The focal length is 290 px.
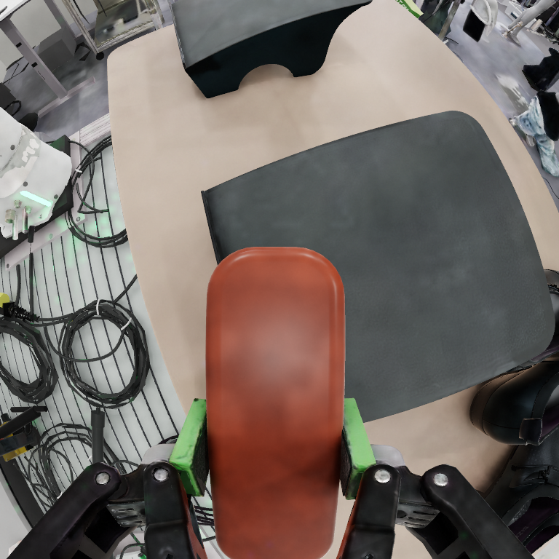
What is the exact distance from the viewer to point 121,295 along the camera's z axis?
1.356ft

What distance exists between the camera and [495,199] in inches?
6.86

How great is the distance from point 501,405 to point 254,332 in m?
0.277

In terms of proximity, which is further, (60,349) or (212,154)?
(60,349)

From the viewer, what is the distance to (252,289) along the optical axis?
0.098 m

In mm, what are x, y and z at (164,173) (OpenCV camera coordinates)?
(-133, -123, 302)

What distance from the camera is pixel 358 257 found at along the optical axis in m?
0.198

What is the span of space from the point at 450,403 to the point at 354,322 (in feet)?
0.616

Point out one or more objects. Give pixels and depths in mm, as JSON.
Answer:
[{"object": "shoe brush", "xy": [263, 416], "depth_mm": 91}]

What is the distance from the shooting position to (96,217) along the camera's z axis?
44.7 centimetres

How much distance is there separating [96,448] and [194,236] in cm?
38.8

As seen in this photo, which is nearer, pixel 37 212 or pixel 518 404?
pixel 518 404

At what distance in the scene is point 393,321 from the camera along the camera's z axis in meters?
0.189

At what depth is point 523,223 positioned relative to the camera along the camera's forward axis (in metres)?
0.167

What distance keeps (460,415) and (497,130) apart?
417 millimetres

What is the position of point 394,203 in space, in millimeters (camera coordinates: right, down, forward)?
(84, -56, 194)

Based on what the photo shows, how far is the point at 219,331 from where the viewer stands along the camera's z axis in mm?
95

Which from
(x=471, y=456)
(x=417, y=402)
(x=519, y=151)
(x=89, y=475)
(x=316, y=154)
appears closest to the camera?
(x=89, y=475)
